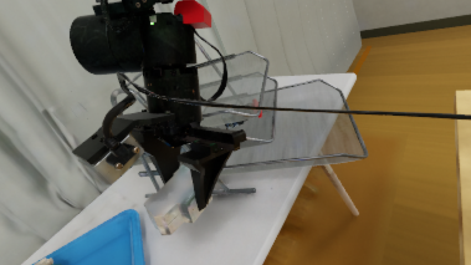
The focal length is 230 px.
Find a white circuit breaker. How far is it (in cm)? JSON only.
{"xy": [172, 205], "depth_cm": 25.1}
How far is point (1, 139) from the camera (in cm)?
46.3
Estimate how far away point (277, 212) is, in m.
0.385
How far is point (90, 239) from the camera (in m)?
0.456
